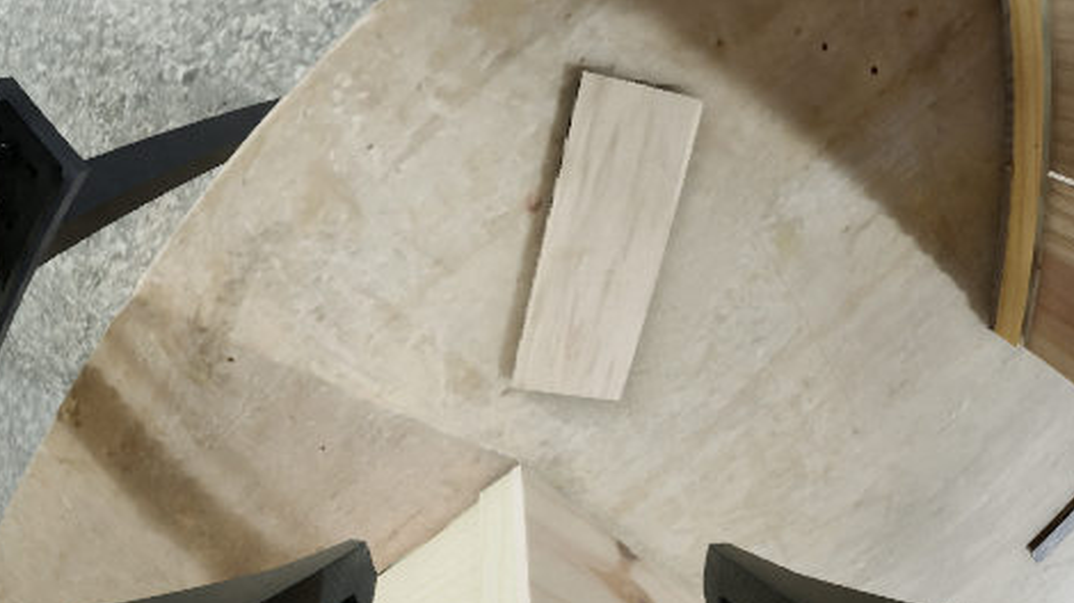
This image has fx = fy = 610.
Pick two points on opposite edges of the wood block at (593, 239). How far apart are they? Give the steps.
Actual size ≈ 5.7 cm
Opposite edges: (545, 228), (662, 255)
Size in pixels = √((662 - 545)² + (255 - 228)²) = 120 px
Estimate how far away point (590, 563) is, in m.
0.311
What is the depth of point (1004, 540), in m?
0.442
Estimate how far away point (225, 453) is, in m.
0.319
